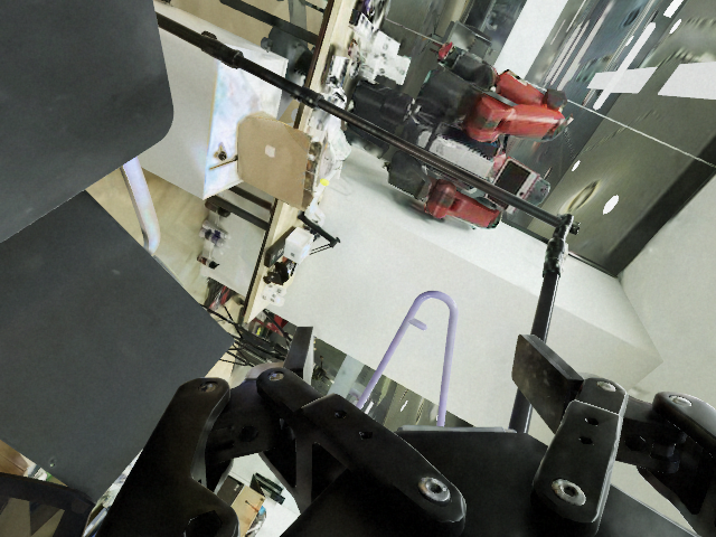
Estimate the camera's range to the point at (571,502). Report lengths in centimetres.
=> 6.8 centimetres.
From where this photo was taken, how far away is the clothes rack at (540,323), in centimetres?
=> 52.3 centimetres.
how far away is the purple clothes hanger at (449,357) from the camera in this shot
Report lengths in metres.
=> 0.329 metres.
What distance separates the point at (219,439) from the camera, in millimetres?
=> 106 millimetres.
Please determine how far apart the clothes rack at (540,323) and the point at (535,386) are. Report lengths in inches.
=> 16.8 inches.
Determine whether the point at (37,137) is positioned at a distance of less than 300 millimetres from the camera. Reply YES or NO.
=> NO.
